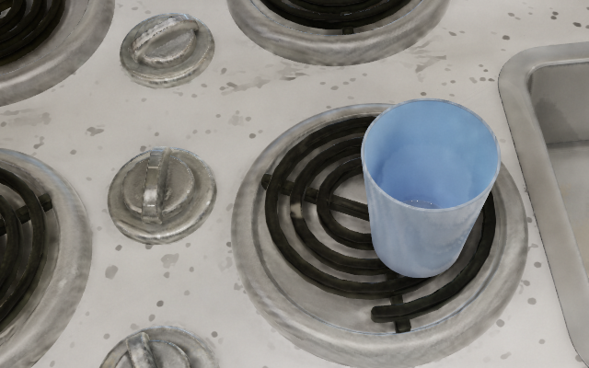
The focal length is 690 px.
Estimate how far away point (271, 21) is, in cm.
38.2
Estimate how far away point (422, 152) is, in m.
0.280
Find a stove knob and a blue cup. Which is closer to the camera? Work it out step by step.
Stove knob: at (158, 177), depth ≈ 32.5 cm
Blue cup: at (444, 186), depth ≈ 29.2 cm
Comparison: 29.2 < 32.5
Closer to the camera: blue cup
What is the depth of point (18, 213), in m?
0.328
